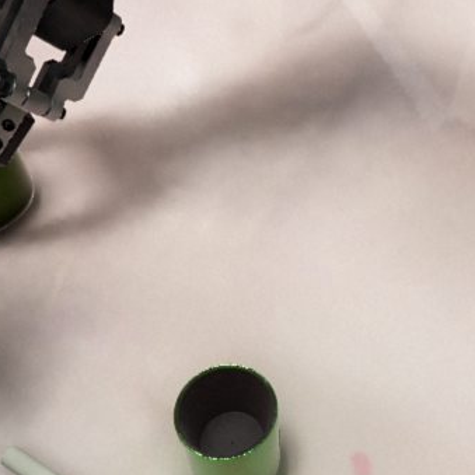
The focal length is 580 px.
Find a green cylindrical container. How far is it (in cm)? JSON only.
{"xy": [224, 428], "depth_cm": 22.3}
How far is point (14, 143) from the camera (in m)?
0.260
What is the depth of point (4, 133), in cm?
25.4
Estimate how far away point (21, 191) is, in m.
0.301
